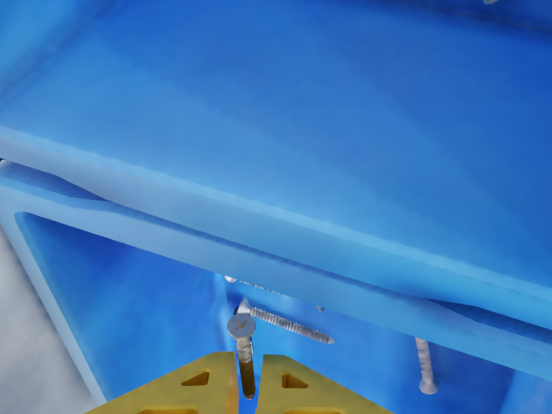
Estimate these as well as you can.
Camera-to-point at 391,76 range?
10.3 centimetres
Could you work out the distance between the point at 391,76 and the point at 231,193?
3.3 centimetres
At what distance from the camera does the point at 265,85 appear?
10.3 centimetres
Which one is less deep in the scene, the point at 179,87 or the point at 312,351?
The point at 179,87
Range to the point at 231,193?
8.7 centimetres
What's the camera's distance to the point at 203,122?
9.7 centimetres
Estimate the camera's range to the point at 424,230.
8.2 centimetres
